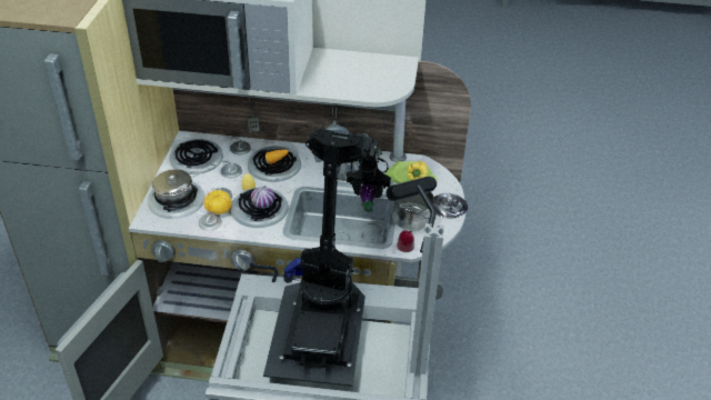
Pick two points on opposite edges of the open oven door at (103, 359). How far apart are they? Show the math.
Physical span ≈ 29.7 cm
Edges: (71, 394), (152, 307)
Apparent span = √((152 - 71)² + (394 - 307)²) = 119 px
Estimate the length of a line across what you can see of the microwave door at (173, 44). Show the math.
Physical span ≈ 26.2 cm
Edges: (130, 44), (247, 44)
Apparent span = 247 - 130 = 117 px
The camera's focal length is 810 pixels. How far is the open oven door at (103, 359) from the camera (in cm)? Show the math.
Depth = focal length · physical span / apparent span = 810 · 29.7 / 119 = 202.2 cm
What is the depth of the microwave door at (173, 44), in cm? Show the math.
Depth = focal length · physical span / apparent span = 810 · 26.2 / 117 = 181.4 cm
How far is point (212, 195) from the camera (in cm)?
188.3
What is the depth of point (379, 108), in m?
2.001
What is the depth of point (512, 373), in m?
2.230
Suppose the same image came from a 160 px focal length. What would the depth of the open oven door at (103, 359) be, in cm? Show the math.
Depth = focal length · physical span / apparent span = 160 · 29.7 / 119 = 39.9 cm
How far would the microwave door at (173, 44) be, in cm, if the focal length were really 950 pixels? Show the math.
Depth = focal length · physical span / apparent span = 950 · 26.2 / 117 = 212.7 cm
